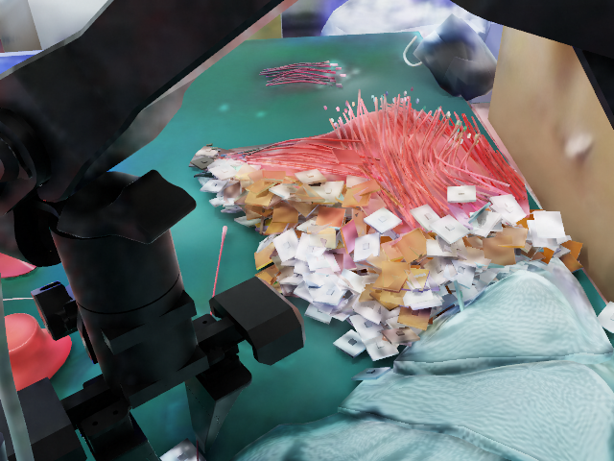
Relative to the camera, is point (129, 23) nearer than point (294, 448)? Format: JSON
Answer: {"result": true}
So how far away from us is point (359, 284) in this picture? Measure in cm. Format: JSON
Answer: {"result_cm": 50.5}
Find the depth of point (115, 351). Measure in cm. Format: JSON
Answer: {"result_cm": 32.5}
Tell me the distance from the viewpoint to point (455, 436). Measure in cm. Format: JSON
Answer: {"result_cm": 42.1}
Quick one: depth of point (168, 241)? Measure in cm. Format: JSON
Answer: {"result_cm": 32.8}
Work out how far point (228, 346) is from the camera's viewpoint. Measure in cm. Format: JSON
Answer: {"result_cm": 40.2}
Point (115, 351) from point (359, 284), distance? Measure in cm. Format: JSON
Answer: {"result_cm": 22.8}
